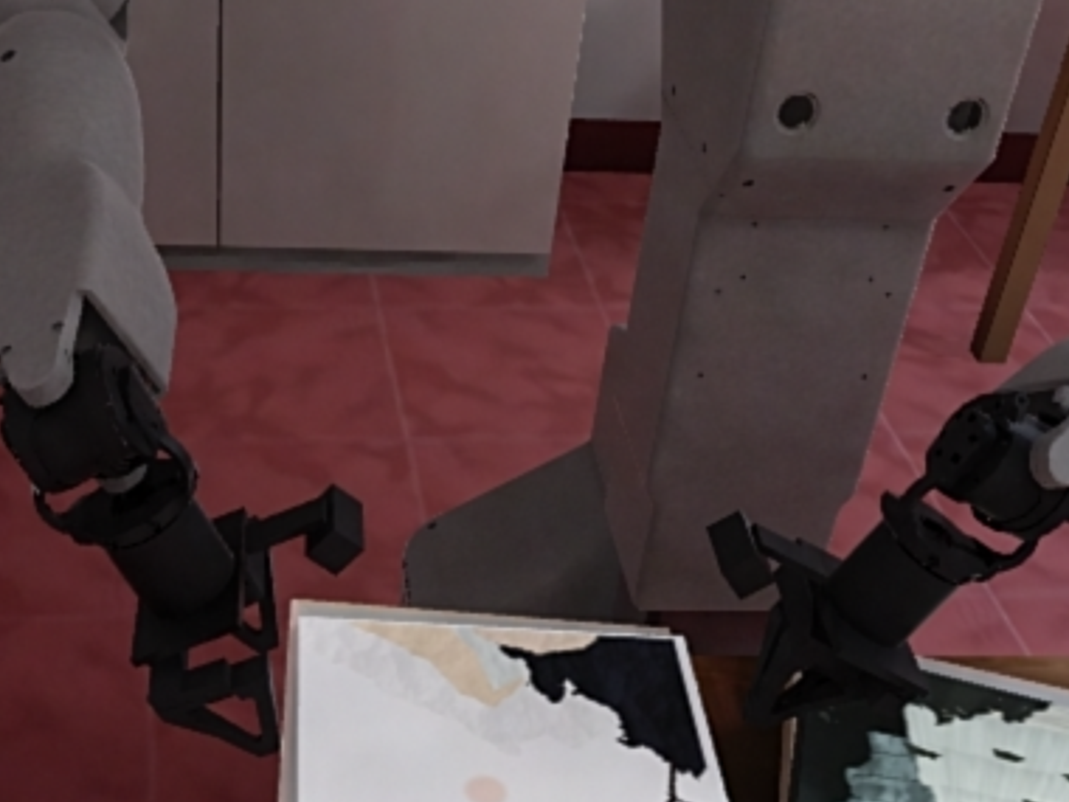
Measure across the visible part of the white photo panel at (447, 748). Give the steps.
Physical span ≈ 25.8 cm
Edge pixels: (295, 743), (716, 759)
Span in the image = √((716 - 295)² + (759 - 743)²) = 421 px
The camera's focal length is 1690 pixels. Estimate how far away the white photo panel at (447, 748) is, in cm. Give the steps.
Distance from the camera = focal length × physical span / span in the image = 1690 × 25.8 / 421 = 103.6 cm
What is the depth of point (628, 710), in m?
1.057
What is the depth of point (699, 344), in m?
1.326
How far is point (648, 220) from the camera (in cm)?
141.0
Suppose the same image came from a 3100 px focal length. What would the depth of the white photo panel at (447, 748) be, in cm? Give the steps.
Distance from the camera = focal length × physical span / span in the image = 3100 × 25.8 / 421 = 190.0 cm
